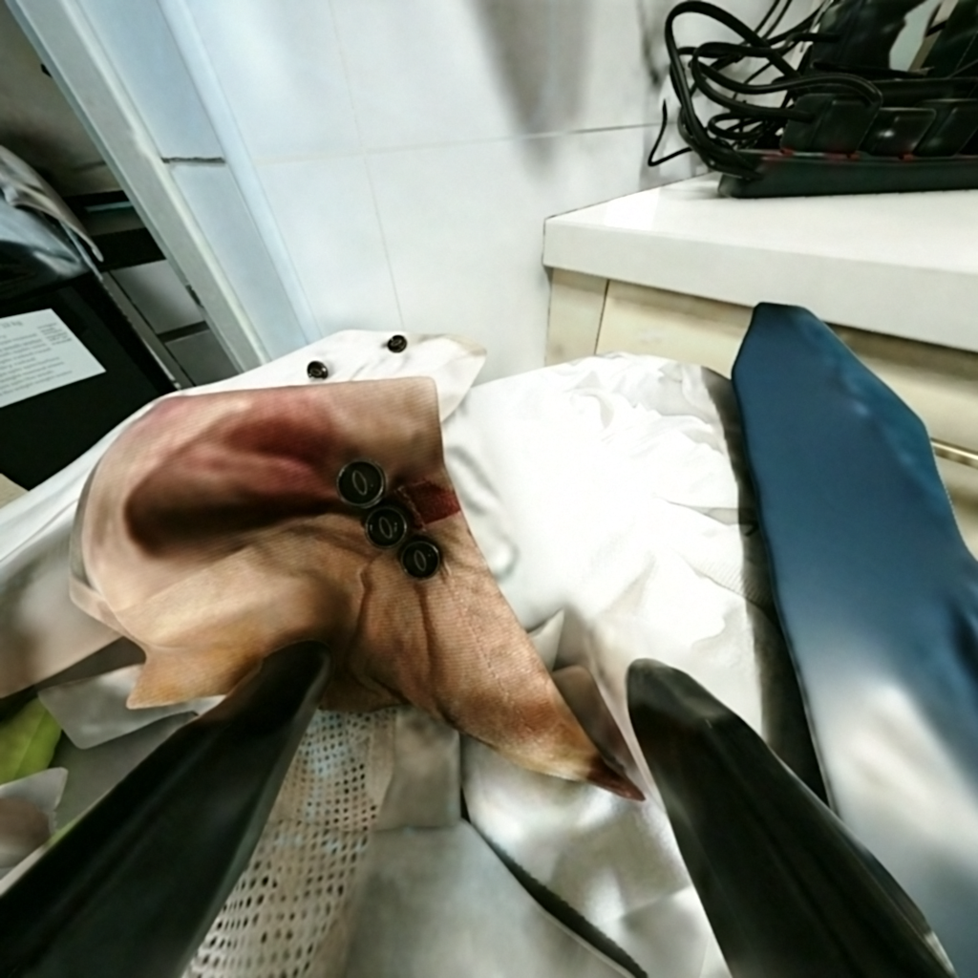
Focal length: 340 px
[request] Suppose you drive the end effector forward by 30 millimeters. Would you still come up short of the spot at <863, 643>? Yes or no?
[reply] no
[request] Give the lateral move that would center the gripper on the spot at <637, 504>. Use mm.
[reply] Maybe 66 millimeters to the right.
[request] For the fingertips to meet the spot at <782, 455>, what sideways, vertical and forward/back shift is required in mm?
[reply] Looks like 128 millimeters to the right, 46 millimeters up and 69 millimeters forward.
